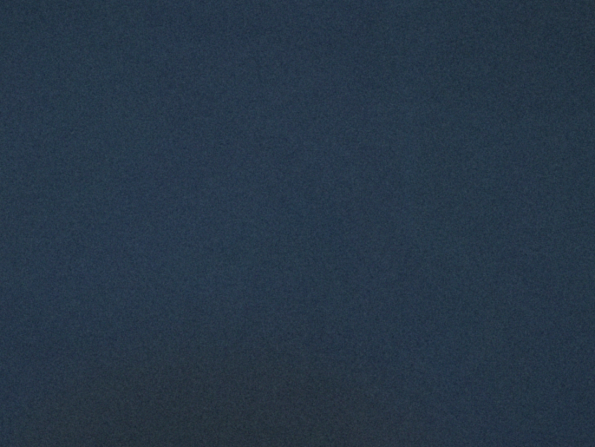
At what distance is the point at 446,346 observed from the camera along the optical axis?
0.646 metres

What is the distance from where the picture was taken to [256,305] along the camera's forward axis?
2.159 ft

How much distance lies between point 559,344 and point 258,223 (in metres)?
0.096

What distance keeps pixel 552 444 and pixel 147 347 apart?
0.120m

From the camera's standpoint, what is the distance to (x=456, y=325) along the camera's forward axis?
64.9 centimetres

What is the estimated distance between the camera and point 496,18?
0.697m

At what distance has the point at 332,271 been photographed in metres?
0.661

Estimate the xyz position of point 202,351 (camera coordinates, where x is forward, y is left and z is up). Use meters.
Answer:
(0.652, 0.027, -0.037)

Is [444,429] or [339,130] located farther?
[339,130]

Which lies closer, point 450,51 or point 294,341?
point 294,341

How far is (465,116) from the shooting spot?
68.2 cm

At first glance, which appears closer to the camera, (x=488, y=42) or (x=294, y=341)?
(x=294, y=341)

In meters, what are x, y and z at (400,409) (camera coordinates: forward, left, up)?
(0.638, -0.029, -0.052)

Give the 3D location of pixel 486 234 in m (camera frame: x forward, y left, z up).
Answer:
(0.662, -0.055, -0.003)

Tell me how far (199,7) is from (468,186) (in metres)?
0.106

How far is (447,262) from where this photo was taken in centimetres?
65.9

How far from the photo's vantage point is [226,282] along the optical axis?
66.2 cm

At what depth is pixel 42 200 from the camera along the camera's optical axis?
681 mm

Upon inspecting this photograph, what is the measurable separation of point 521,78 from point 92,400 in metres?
0.163

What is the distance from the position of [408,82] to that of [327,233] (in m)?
0.056
